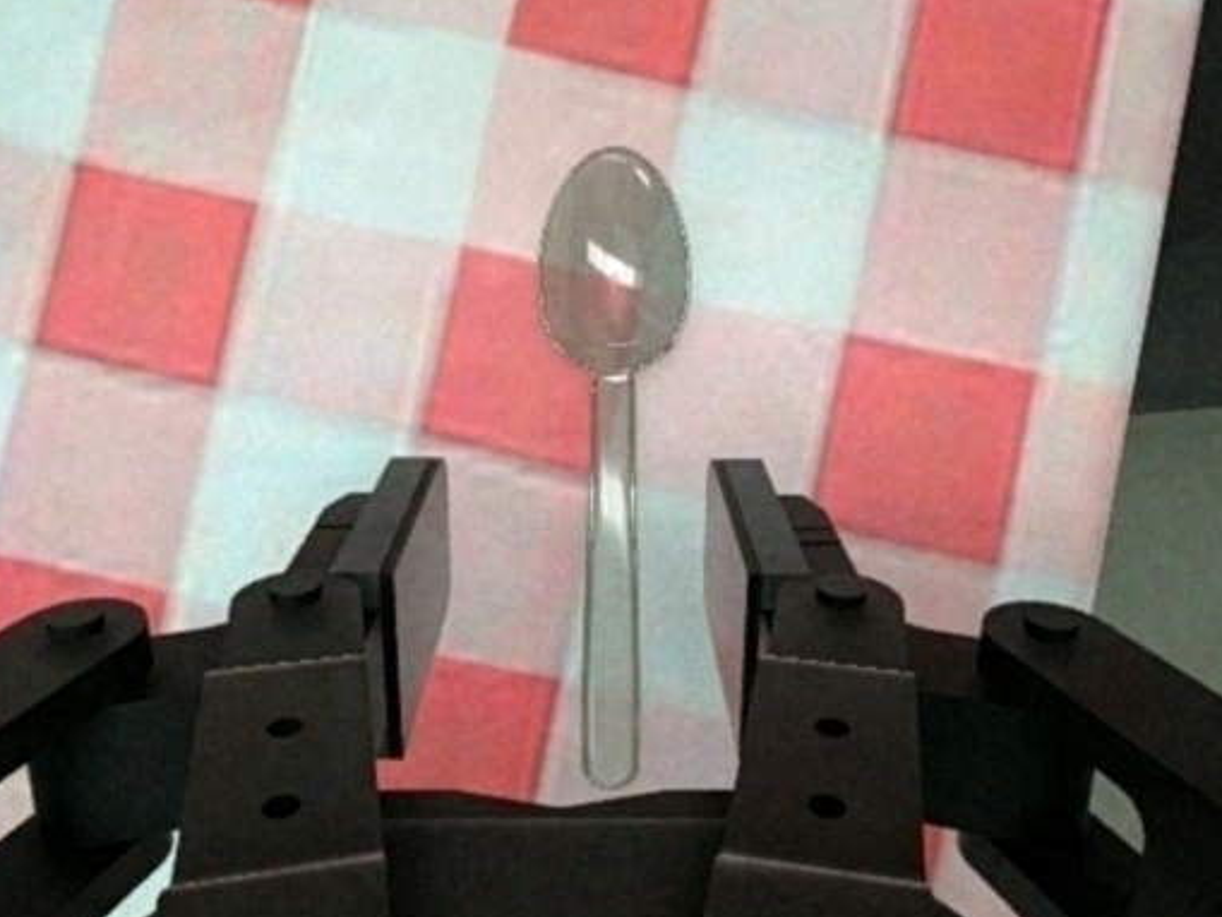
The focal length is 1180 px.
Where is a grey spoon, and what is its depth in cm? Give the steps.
Position in the image: (627, 200)
Endpoints: (614, 146), (614, 789)
Apparent size = 789 - 146 = 643 px
Real size ≈ 12.7 cm
Distance = focal length × real size / apparent size = 1180 × 12.7 / 643 = 23.3 cm
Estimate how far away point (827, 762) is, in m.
0.080
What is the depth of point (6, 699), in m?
0.094
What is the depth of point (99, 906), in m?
0.104
